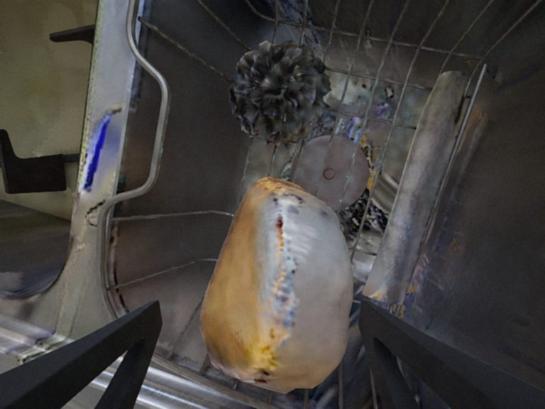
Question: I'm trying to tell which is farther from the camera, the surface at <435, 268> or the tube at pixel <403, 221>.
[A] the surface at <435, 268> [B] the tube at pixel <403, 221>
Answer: A

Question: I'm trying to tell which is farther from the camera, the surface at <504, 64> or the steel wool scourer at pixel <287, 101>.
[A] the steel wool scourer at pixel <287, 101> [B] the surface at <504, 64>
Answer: B

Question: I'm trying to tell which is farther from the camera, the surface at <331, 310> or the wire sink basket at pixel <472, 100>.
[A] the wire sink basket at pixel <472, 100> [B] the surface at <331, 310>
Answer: A

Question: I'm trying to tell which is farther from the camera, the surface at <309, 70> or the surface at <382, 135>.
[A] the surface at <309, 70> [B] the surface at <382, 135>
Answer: B

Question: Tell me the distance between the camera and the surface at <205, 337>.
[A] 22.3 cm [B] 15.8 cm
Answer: B

